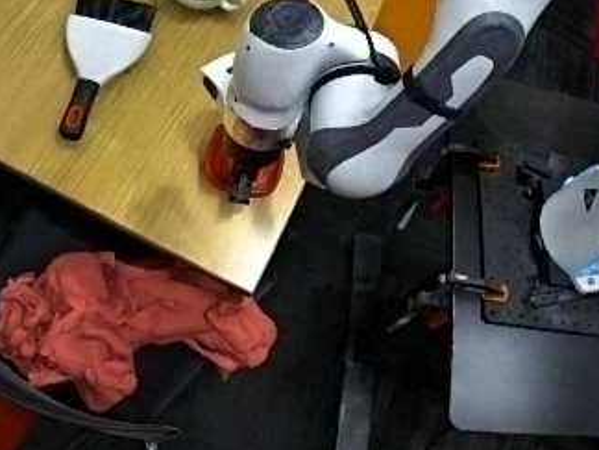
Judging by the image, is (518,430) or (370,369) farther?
(370,369)

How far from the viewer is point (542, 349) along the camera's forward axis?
89.8 cm

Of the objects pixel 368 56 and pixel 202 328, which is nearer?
pixel 368 56

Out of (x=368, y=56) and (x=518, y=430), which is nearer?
(x=368, y=56)

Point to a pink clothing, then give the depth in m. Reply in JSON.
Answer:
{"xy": [93, 321], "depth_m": 0.938}

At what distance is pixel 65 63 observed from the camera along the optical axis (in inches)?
37.52

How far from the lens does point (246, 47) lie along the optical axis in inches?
23.32

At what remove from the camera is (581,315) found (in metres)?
0.92

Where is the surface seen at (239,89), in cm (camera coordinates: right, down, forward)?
(-6.0, -13.7, 64.2)

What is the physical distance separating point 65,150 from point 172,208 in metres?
0.18

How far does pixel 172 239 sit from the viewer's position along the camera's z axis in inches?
34.95

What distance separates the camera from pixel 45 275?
3.290 feet

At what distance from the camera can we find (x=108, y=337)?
938 millimetres

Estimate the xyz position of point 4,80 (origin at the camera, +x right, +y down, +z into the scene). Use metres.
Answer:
(-0.461, -0.223, 0.914)

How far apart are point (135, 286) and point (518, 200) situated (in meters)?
0.64

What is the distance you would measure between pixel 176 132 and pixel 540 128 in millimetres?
624

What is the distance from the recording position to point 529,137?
3.458ft

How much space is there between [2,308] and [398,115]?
732mm
